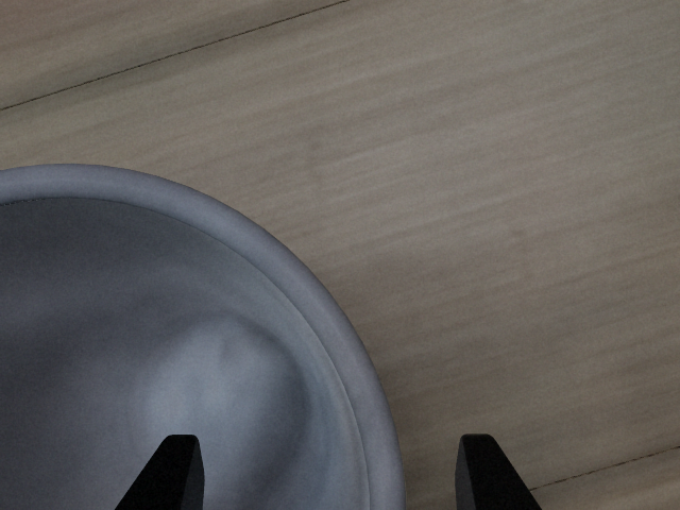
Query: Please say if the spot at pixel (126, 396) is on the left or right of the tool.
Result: left
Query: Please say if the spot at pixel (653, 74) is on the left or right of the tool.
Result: right
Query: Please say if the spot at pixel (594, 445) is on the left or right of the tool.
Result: right
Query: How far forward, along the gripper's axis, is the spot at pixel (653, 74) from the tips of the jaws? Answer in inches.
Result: 5.8
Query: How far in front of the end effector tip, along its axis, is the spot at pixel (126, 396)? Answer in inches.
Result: 3.3
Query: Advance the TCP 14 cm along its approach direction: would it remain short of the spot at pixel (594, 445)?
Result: no
